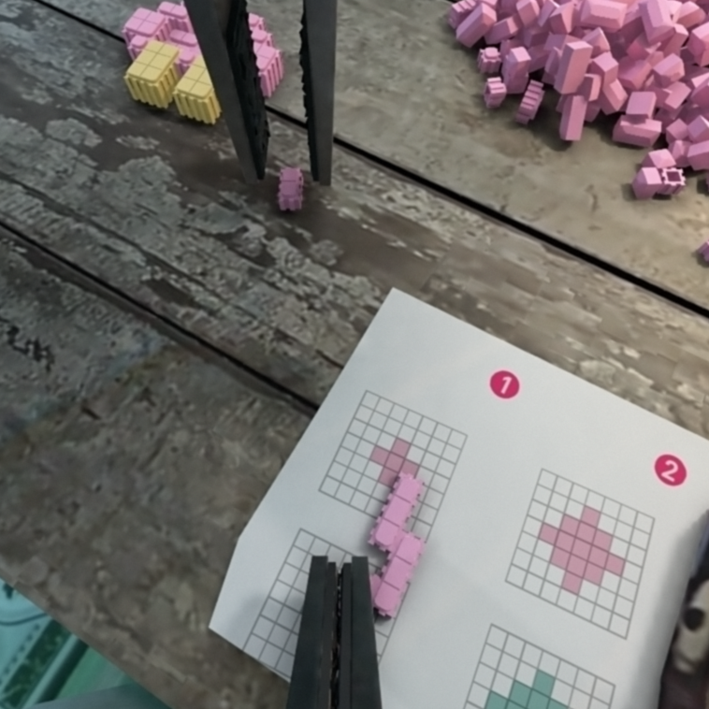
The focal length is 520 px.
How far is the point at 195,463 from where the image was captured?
15.8cm

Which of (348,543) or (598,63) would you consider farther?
(598,63)

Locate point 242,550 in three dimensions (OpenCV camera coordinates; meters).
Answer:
(-0.032, 0.056, 0.147)

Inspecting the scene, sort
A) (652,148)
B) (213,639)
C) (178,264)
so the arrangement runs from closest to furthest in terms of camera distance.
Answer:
1. (213,639)
2. (178,264)
3. (652,148)

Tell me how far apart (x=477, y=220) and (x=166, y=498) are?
0.467 ft

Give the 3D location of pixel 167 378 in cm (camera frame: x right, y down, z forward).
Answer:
(-6.1, 0.8, 16.8)

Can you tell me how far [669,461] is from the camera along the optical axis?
0.515ft

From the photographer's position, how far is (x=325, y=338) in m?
0.173

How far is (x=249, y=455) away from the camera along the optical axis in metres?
0.159

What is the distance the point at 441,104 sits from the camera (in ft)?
0.695

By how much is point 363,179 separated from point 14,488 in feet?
0.512

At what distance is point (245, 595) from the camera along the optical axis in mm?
143

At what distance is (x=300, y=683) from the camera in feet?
0.326

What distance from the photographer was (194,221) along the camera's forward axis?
19.0 centimetres

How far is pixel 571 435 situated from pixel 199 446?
115mm

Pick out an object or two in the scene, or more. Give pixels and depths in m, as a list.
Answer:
- piled pink block (604, 19): 0.188 m

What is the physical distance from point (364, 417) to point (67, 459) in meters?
0.092

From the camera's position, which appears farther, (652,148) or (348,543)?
(652,148)
